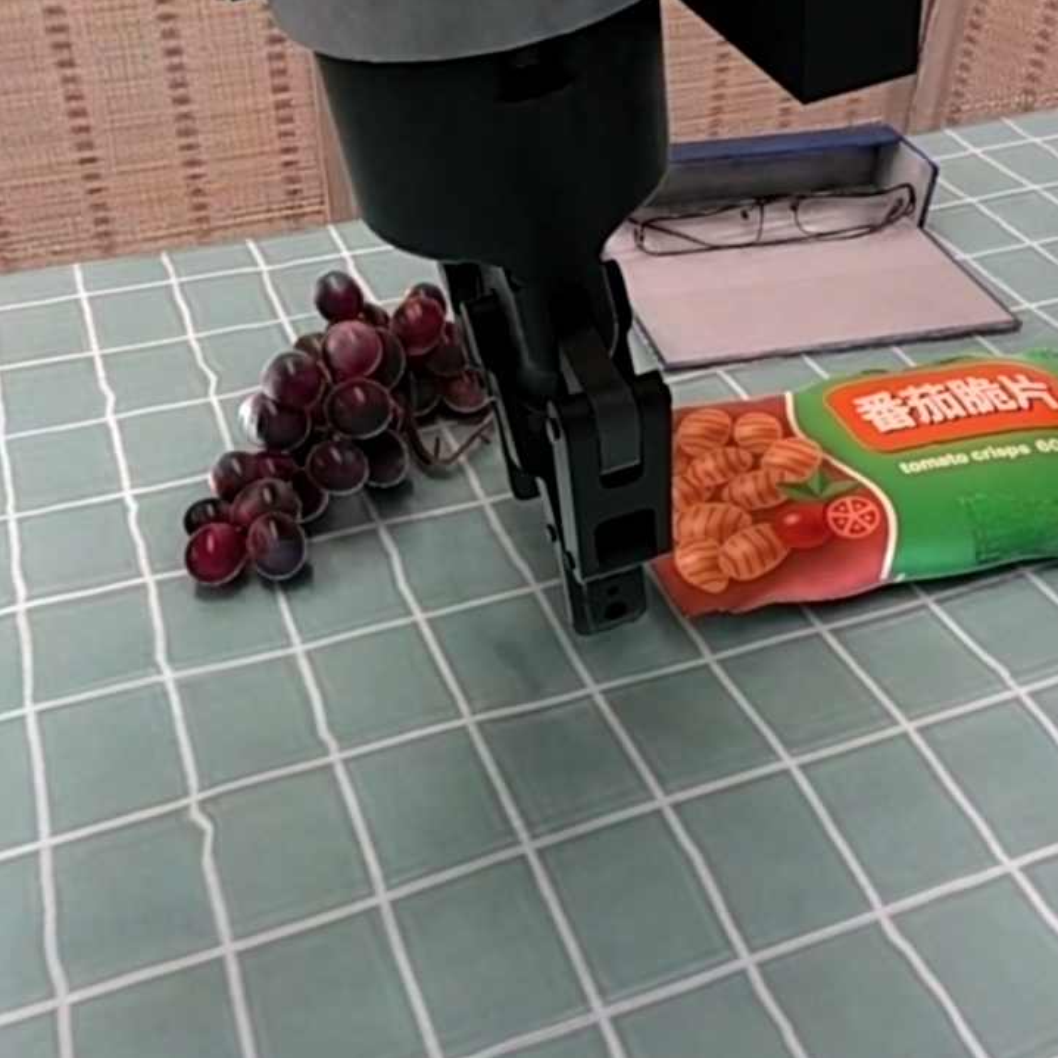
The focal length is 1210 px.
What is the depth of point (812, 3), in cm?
23.1
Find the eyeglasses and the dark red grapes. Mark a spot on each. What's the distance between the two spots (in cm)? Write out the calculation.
Eyeglasses: pixel (651, 237), depth ~ 54.7 cm
Dark red grapes: pixel (403, 368), depth ~ 43.9 cm
Difference in the image plane ~ 12.7 cm
Depth difference = 54.7 - 43.9 = 10.8 cm
Total distance = sqrt(difference in the image plane**2 + depth difference**2) = sqrt(12.7**2 + 10.8**2) = 16.7 cm
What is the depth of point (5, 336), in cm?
49.1
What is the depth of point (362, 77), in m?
0.240
